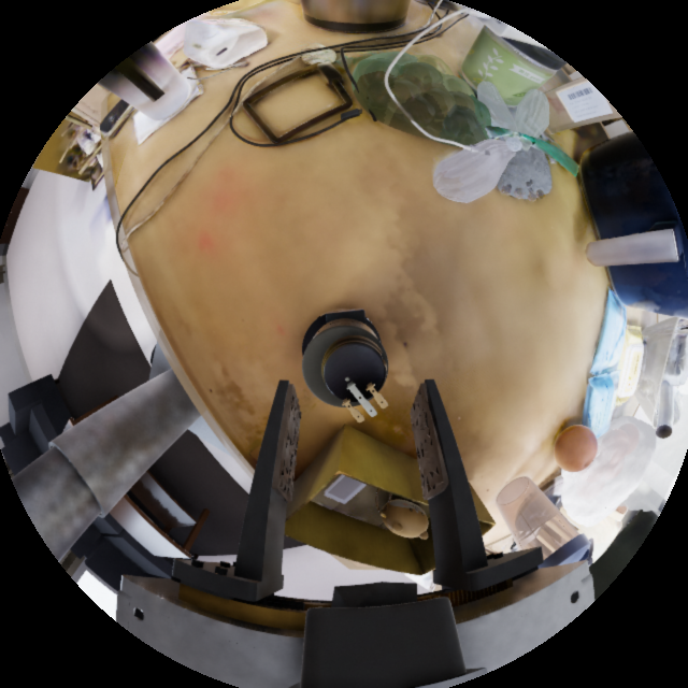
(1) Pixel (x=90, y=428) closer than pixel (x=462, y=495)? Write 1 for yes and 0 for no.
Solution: 0
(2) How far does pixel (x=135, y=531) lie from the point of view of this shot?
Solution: About 33.3in
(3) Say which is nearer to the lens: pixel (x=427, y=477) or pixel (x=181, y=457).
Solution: Pixel (x=427, y=477)
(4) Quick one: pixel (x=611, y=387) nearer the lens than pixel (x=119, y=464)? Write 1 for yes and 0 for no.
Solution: 1
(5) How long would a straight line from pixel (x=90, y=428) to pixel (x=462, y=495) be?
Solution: About 19.8in
